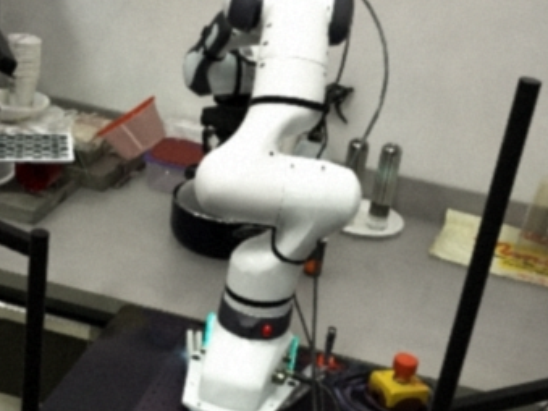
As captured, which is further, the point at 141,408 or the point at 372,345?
the point at 372,345

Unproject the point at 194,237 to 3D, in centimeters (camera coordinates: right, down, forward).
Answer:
(-17.2, 6.9, 222.2)

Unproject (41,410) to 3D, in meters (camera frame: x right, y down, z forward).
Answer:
(-0.365, 0.320, 1.582)

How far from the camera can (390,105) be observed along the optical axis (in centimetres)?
258.7

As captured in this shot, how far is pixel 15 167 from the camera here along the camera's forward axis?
7.785 feet

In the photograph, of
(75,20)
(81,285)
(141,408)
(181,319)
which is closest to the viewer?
(141,408)

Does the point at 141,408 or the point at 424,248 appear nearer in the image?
the point at 141,408

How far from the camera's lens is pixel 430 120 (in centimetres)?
257.6

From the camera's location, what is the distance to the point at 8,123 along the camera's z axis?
2628mm

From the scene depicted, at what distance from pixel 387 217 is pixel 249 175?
106.0cm

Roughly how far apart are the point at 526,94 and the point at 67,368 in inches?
52.77

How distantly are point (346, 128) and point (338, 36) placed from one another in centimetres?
95.1

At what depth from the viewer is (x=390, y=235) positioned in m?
2.524

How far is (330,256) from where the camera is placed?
236.1 cm

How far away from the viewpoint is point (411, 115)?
2.583 meters

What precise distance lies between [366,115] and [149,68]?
1.904 feet

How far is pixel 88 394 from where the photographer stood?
164.2cm
